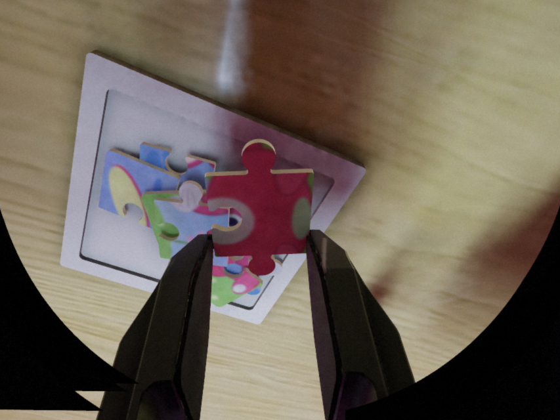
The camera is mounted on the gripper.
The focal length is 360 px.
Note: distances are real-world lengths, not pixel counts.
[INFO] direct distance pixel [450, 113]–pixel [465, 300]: 0.11 m
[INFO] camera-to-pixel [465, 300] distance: 0.20 m
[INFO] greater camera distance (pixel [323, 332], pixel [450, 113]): pixel [450, 113]
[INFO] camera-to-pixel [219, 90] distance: 0.13 m
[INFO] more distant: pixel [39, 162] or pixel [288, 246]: pixel [39, 162]
